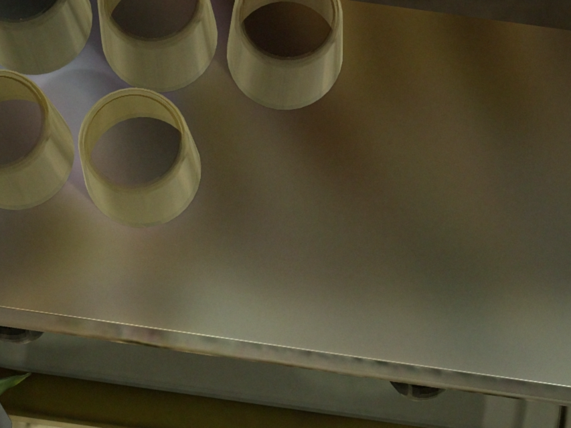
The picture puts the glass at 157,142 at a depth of nine hundred seventy-nine millimetres.
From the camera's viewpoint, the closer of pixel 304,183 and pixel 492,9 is pixel 492,9.
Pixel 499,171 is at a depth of one thousand seventy millimetres.
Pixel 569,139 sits one thousand seventy-four millimetres from the camera.
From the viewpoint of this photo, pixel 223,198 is one thousand sixty-five millimetres away.
